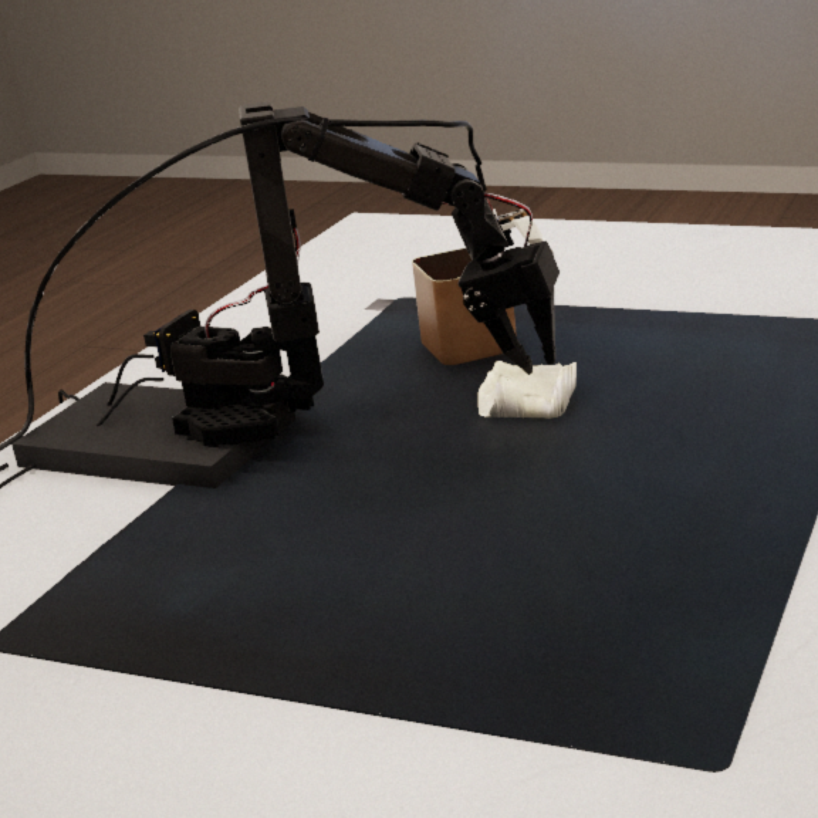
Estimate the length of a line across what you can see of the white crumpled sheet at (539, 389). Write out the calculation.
Physical size ≈ 7.8 cm
Opposite edges: (480, 388), (573, 390)
Size in pixels = √((573 - 480)² + (390 - 388)²) = 93 px
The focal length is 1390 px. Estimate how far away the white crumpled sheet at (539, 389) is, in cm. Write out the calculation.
Distance = focal length × physical size / size in pixels = 1390 × 7.8 / 93 = 116.6 cm
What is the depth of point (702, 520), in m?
0.961
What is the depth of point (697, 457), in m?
1.046
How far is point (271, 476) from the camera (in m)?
1.077
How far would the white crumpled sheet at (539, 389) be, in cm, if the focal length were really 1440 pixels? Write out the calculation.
Distance = focal length × physical size / size in pixels = 1440 × 7.8 / 93 = 120.8 cm
